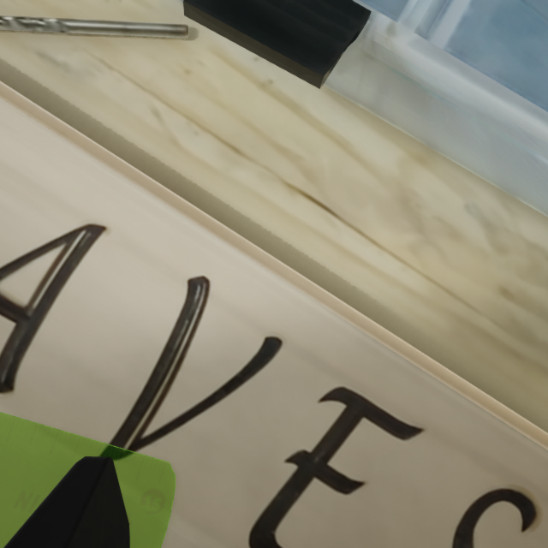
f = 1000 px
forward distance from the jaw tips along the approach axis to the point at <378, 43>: 141 millimeters
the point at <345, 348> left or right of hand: left
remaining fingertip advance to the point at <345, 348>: 104 millimeters
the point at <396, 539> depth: 232 millimeters
